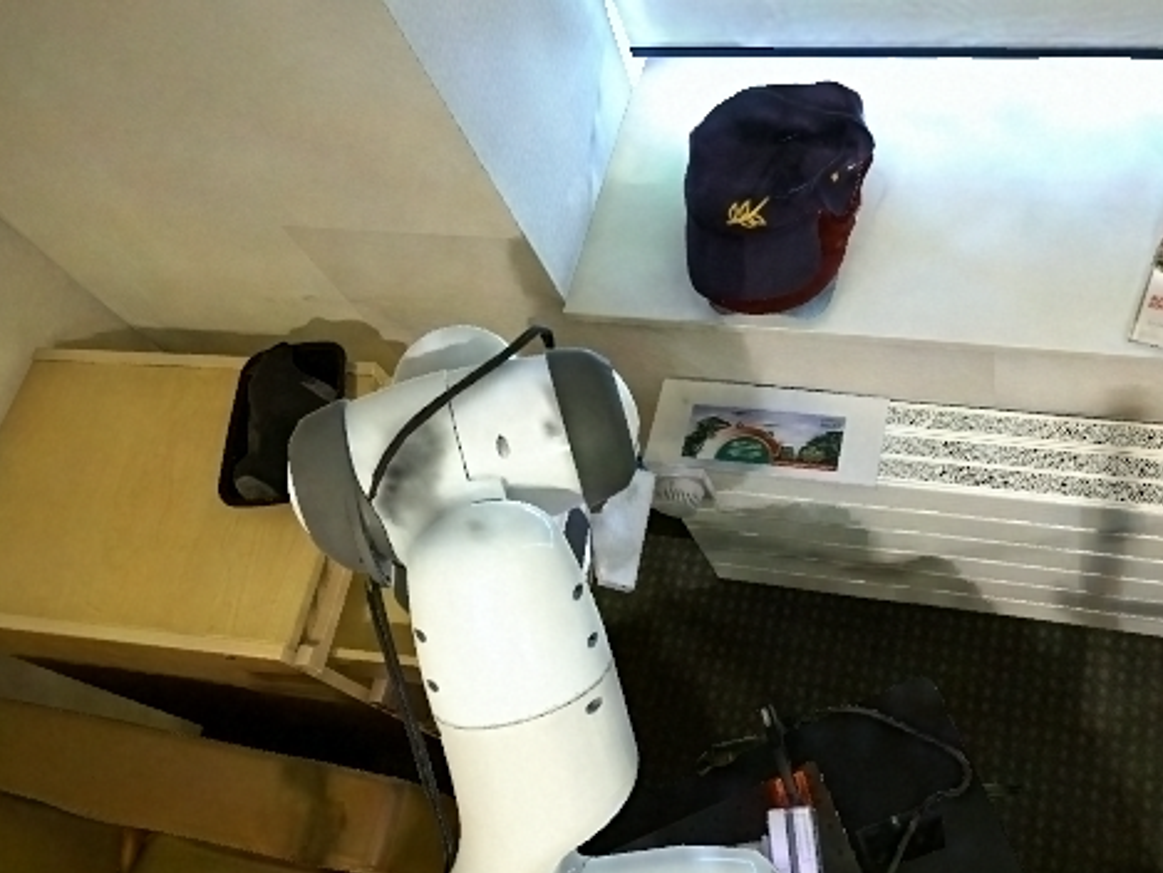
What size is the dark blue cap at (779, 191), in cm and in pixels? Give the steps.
Real size ~ 23.8 cm
Opposite edges: (779, 84), (779, 296)
Apparent size = 296 - 84 = 212 px
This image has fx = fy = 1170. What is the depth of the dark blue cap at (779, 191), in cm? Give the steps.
Depth = focal length * real size / apparent size = 1170 * 23.8 / 212 = 131.3 cm
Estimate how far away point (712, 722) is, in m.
1.967
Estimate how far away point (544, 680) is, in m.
0.646
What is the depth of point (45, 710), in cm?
143.0
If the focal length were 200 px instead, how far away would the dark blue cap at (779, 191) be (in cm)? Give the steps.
Depth = focal length * real size / apparent size = 200 * 23.8 / 212 = 22.5 cm
